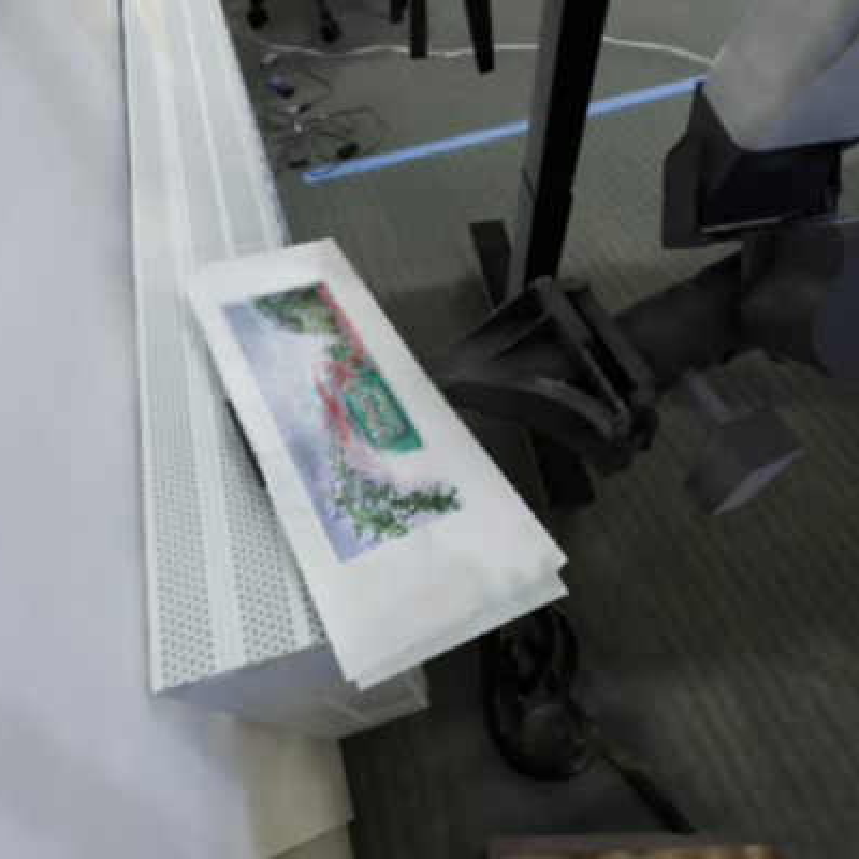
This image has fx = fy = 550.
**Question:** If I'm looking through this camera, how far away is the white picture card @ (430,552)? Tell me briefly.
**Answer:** Depth: 0.289 metres.

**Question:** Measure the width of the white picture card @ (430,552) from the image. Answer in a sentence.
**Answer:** I'd estimate 0.126 metres.

